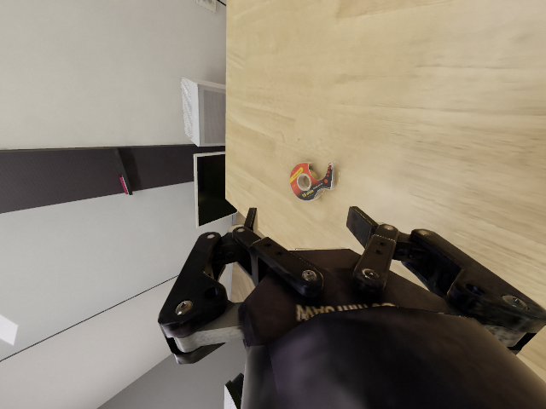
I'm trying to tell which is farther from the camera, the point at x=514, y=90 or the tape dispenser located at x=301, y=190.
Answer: the tape dispenser located at x=301, y=190
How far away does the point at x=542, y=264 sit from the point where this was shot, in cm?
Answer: approximately 13.5 centimetres
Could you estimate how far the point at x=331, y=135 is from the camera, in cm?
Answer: approximately 23.5 centimetres
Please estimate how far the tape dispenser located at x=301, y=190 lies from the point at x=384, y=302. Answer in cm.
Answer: approximately 22.7 centimetres
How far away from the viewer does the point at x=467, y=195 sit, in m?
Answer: approximately 0.156 metres
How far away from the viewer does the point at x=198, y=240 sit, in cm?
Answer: approximately 10.1 centimetres
